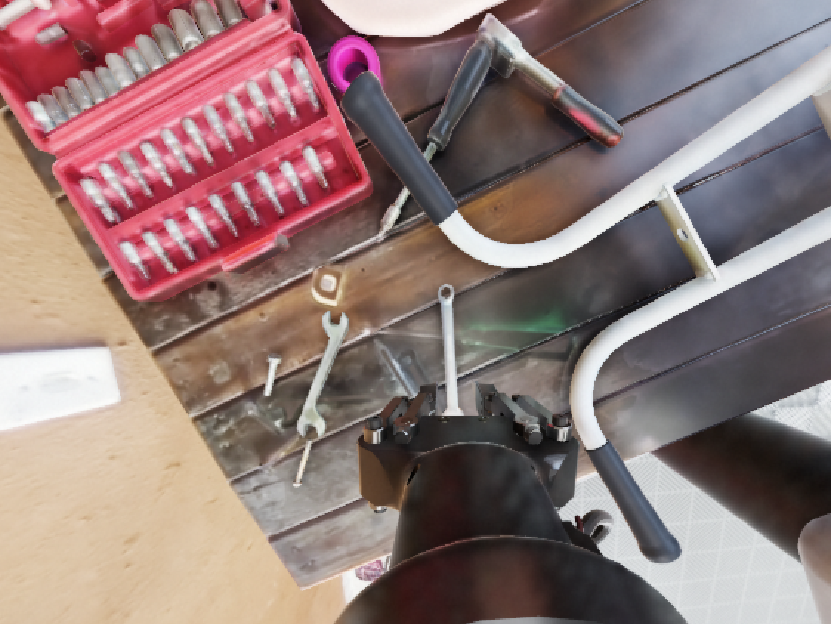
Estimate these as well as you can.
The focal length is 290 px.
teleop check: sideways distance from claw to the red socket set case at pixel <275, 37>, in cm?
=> 14.1 cm left
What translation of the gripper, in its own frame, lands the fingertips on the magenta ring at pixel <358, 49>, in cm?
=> 7.9 cm left, 26.8 cm up and 4.7 cm forward
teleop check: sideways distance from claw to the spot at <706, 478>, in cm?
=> 32.9 cm right
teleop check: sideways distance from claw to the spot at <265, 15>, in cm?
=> 14.7 cm left
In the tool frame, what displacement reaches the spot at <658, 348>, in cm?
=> 20.8 cm right, 2.0 cm up and 5.9 cm forward
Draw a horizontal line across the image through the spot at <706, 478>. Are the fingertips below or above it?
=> above
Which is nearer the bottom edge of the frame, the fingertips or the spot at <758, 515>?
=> the spot at <758, 515>
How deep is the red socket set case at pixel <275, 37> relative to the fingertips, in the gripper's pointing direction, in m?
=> 0.039 m
